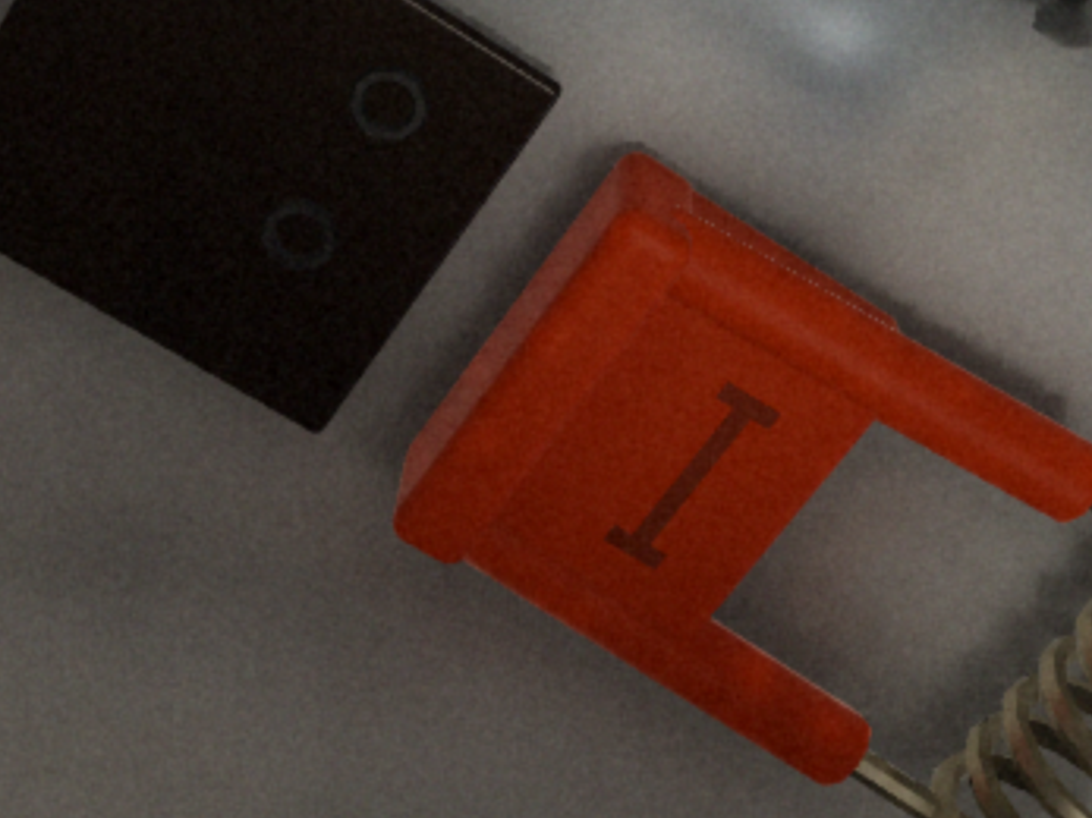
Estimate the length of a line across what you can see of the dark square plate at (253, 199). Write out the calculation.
Real size: about 2.2 cm
Opposite edges: (14, 0), (434, 270)
Size in pixels = sqrt((434 - 14)^2 + (270 - 0)^2) = 499 px
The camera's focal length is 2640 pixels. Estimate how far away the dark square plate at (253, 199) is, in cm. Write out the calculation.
Distance from the camera = focal length * real size / size in pixels = 2640 * 2.2 / 499 = 11.6 cm
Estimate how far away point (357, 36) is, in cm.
11.8
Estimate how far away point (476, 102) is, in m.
0.119
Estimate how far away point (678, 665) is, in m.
0.129
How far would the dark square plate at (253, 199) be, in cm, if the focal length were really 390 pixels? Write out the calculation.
Distance from the camera = focal length * real size / size in pixels = 390 * 2.2 / 499 = 1.7 cm
